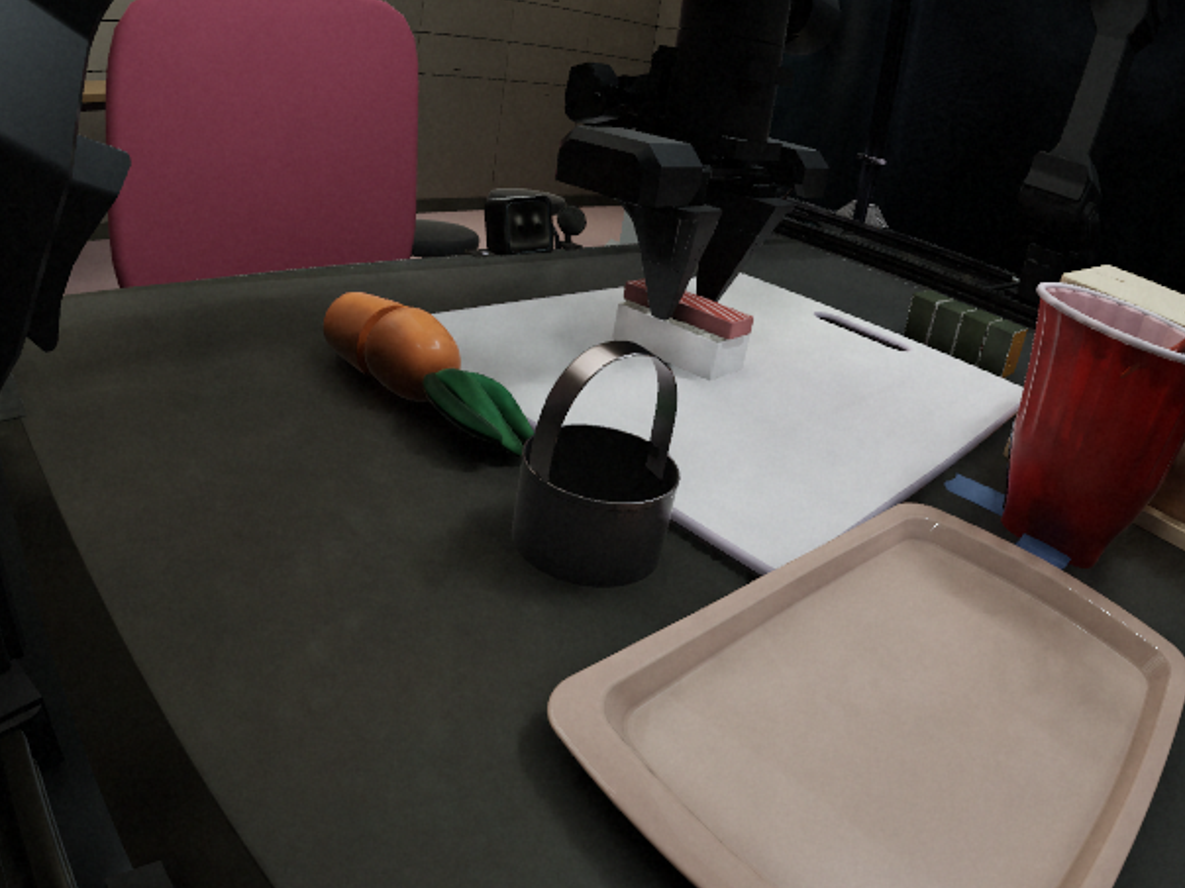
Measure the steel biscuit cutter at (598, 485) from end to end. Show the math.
True size: about 8.2 cm
Edges: (585, 586), (617, 341)
Size in the image = sqrt((617 - 585)^2 + (586 - 341)^2) = 247 px
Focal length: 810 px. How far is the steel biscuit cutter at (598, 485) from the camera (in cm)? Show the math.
Distance from the camera = focal length * true size / size in the image = 810 * 8.2 / 247 = 26.9 cm
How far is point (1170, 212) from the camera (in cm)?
72.3
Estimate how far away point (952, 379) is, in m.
0.497
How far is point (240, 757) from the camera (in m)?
0.179
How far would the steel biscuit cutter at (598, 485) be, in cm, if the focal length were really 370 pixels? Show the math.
Distance from the camera = focal length * true size / size in the image = 370 * 8.2 / 247 = 12.3 cm
